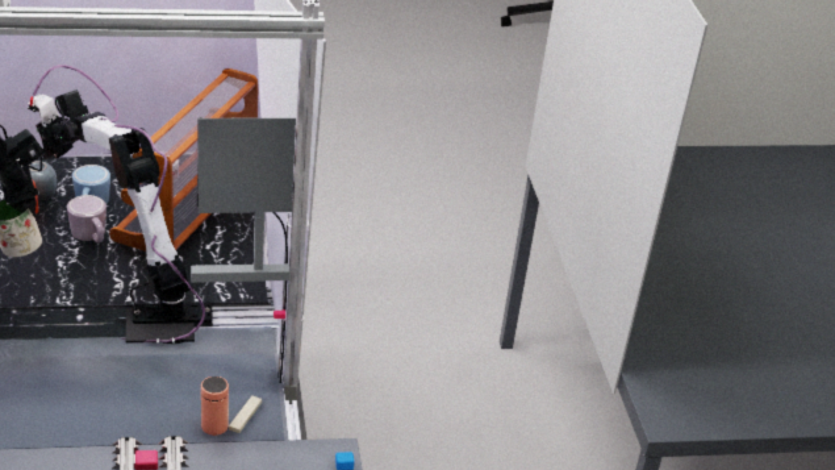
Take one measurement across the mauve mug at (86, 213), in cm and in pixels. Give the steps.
Real size: about 12.5 cm
Edge pixels: (86, 194), (86, 240)
Size in pixels = 240 - 194 = 46 px
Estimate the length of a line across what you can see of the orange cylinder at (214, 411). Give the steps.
Real size: about 14.1 cm
Edge pixels: (214, 376), (214, 435)
Size in pixels = 435 - 376 = 59 px
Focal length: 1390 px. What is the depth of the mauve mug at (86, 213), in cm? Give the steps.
Distance = focal length * real size / size in pixels = 1390 * 12.5 / 46 = 377.7 cm
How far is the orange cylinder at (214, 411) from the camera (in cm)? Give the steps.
Distance = focal length * real size / size in pixels = 1390 * 14.1 / 59 = 332.2 cm
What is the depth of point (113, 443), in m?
3.155
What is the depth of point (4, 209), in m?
3.453
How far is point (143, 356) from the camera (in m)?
3.390
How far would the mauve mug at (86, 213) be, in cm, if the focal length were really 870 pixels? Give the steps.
Distance = focal length * real size / size in pixels = 870 * 12.5 / 46 = 236.4 cm
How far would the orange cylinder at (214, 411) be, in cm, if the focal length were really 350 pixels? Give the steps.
Distance = focal length * real size / size in pixels = 350 * 14.1 / 59 = 83.6 cm
